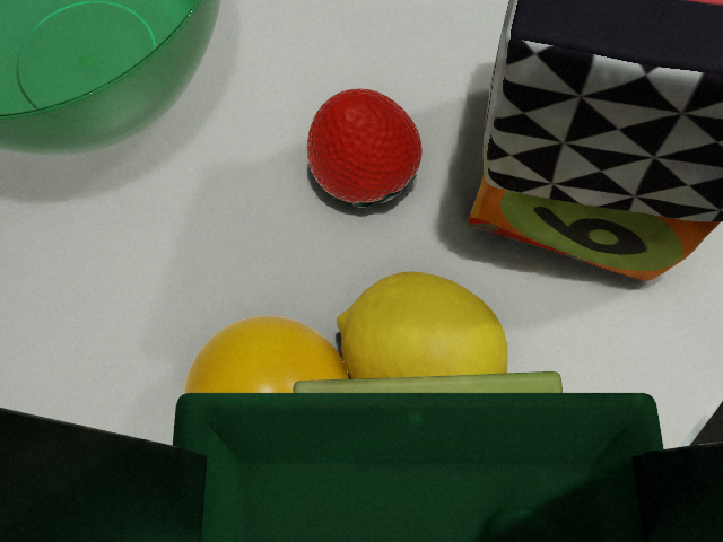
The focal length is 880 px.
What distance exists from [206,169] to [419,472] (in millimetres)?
293

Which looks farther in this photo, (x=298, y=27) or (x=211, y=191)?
(x=298, y=27)

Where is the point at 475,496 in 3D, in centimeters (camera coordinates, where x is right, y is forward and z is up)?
(1.3, 9.7, -2.5)

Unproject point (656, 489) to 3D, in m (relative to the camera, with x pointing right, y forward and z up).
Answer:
(0.030, 0.089, -0.022)

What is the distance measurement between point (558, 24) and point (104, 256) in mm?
222

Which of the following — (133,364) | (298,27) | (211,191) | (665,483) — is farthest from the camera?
(298,27)

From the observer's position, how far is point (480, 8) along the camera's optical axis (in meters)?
0.40

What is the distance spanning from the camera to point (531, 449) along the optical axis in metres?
0.10

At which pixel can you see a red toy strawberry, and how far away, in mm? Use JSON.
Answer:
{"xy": [382, 150], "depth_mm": 332}

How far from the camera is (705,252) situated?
1.168 ft

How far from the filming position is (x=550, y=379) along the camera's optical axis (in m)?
0.18

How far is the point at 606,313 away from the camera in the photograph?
1.142 feet

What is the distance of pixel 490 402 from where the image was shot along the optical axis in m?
0.10

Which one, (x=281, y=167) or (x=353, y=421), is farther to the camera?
(x=281, y=167)

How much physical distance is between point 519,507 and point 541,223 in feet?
0.80

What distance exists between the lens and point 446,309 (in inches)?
11.58

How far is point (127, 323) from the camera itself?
351 millimetres

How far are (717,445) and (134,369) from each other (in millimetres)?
294
